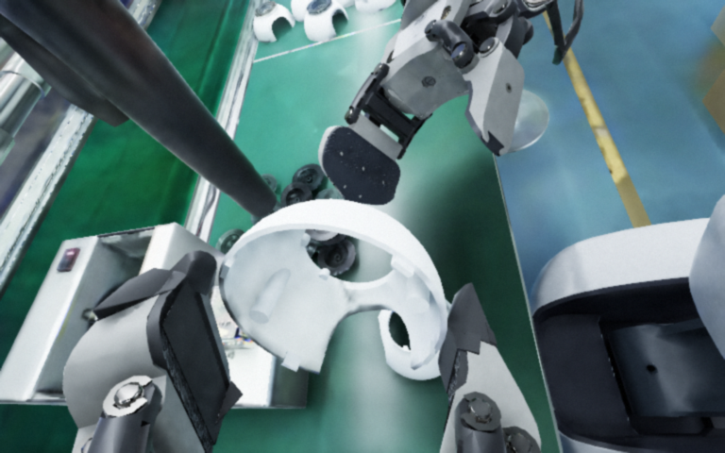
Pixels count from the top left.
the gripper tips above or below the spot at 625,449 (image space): Above.
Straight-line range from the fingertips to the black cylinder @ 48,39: 158 millimeters.
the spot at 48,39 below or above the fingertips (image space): Above.
